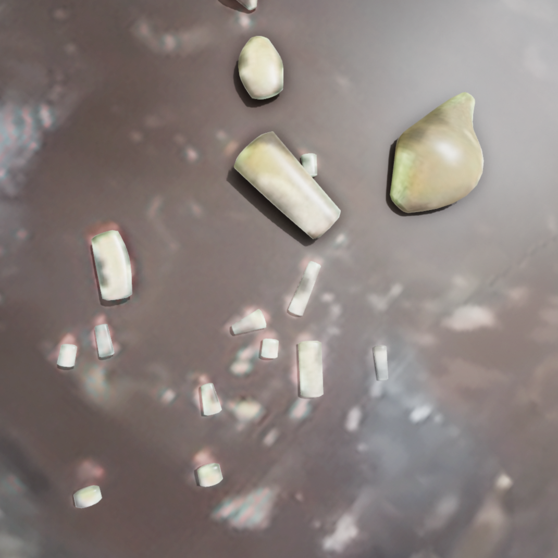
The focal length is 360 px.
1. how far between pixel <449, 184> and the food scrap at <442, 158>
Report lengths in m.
0.008 metres
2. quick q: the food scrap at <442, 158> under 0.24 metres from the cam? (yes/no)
yes
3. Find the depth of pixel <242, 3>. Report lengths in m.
0.109 metres
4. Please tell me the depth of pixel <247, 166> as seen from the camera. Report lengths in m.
0.104 metres
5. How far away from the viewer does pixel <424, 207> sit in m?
0.108 metres
